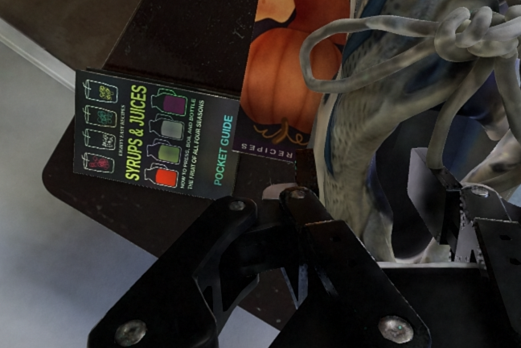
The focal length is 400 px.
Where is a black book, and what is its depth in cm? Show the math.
Position in the image: (139, 148)
Endpoints: (143, 185), (164, 81)
Apparent size = √((164 - 143)² + (185 - 81)²) = 106 px
True size ≈ 14.6 cm
Depth = focal length · true size / apparent size = 400 · 14.6 / 106 = 55.1 cm
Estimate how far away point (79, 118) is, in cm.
52.1
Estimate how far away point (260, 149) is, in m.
0.249
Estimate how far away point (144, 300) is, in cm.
8.2
